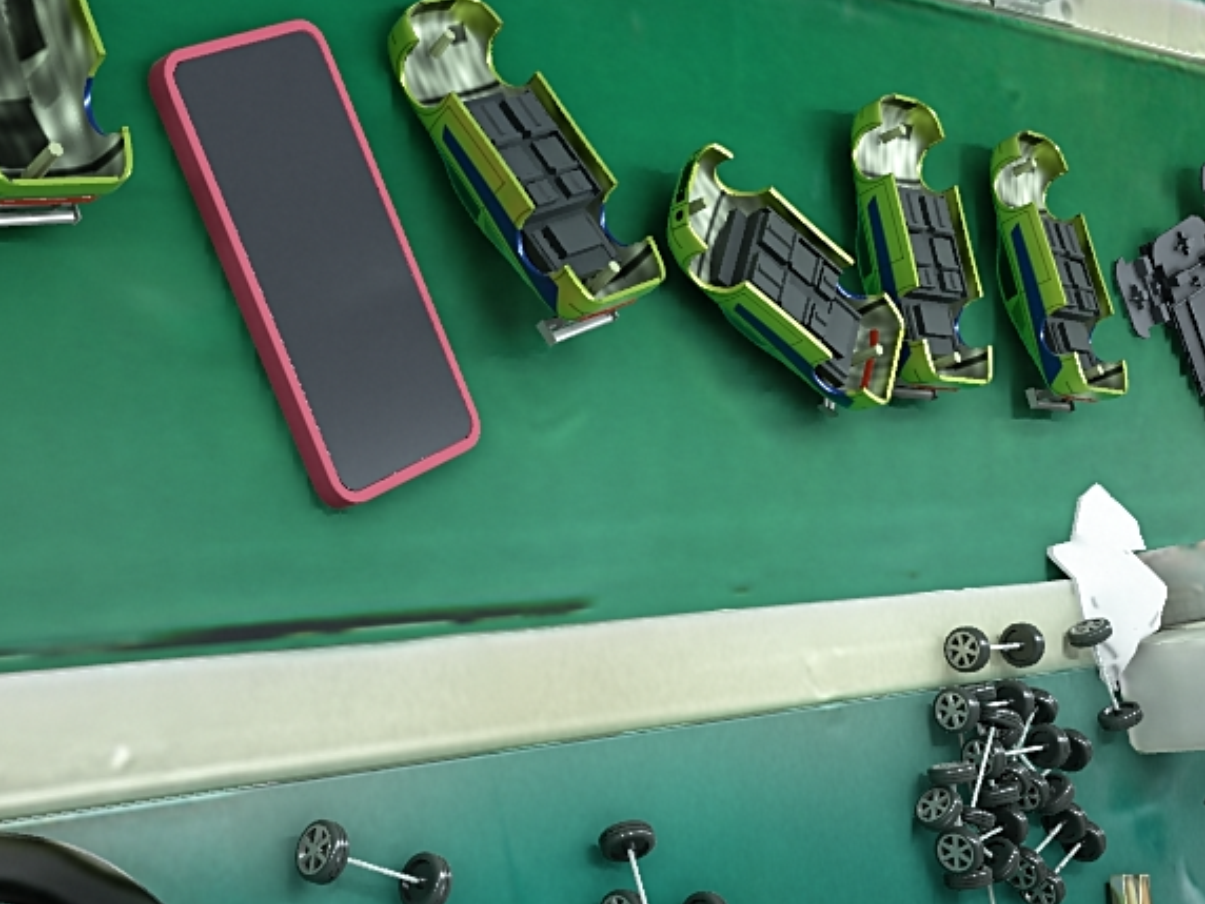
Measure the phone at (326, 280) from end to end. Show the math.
Actual span ≈ 16.8 cm
Opposite edges: (225, 36), (408, 478)
Span in pixels = √((408 - 225)² + (478 - 36)²) = 478 px
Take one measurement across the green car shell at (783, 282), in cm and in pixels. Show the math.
Actual span ≈ 5.8 cm
Opposite edges: (737, 330), (827, 238)
Span in pixels = √((827 - 737)² + (330 - 238)²) = 129 px
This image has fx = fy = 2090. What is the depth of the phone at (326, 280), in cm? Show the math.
Distance from the camera = focal length · actual span / span in pixels = 2090 · 16.8 / 478 = 73.5 cm
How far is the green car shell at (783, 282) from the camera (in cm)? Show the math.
Distance from the camera = focal length · actual span / span in pixels = 2090 · 5.8 / 129 = 94.0 cm
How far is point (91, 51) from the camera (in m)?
0.655
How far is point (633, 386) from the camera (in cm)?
85.3
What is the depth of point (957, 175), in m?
1.051
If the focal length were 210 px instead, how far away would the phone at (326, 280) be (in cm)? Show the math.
Distance from the camera = focal length · actual span / span in pixels = 210 · 16.8 / 478 = 7.4 cm
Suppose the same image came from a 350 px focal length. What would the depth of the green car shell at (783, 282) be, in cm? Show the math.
Distance from the camera = focal length · actual span / span in pixels = 350 · 5.8 / 129 = 15.7 cm
